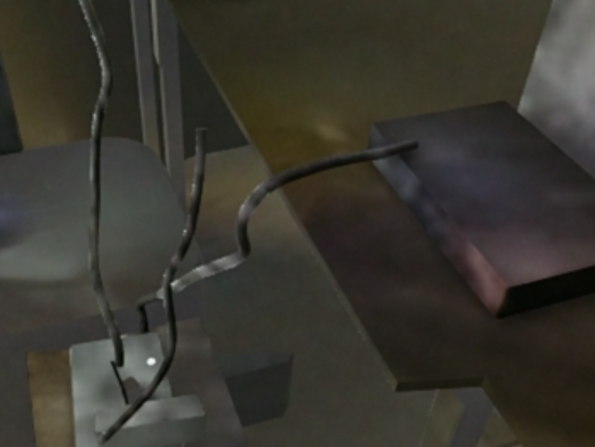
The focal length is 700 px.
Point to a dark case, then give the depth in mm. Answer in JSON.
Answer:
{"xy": [537, 231], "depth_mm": 550}

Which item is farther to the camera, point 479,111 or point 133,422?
point 479,111

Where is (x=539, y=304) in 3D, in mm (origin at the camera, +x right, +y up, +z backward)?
(181, -61, -531)

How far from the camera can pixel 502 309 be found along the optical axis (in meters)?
0.52

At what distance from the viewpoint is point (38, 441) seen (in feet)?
2.21

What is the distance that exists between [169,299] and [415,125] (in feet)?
0.92

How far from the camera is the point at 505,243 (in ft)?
1.76

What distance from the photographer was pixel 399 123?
2.151ft

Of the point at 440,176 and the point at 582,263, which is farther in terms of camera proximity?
the point at 440,176

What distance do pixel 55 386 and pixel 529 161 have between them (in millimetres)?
519

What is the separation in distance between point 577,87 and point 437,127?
0.417 ft

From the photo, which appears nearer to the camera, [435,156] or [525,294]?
[525,294]

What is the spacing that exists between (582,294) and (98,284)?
403 millimetres

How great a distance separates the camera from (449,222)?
0.56 m

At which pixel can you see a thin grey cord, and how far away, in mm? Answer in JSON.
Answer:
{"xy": [292, 174], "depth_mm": 549}

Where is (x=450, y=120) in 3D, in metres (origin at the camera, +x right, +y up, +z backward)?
(0.144, 0.097, -0.666)

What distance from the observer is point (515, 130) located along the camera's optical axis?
659mm

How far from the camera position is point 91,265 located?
0.63 m

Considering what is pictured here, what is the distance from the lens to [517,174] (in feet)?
1.99
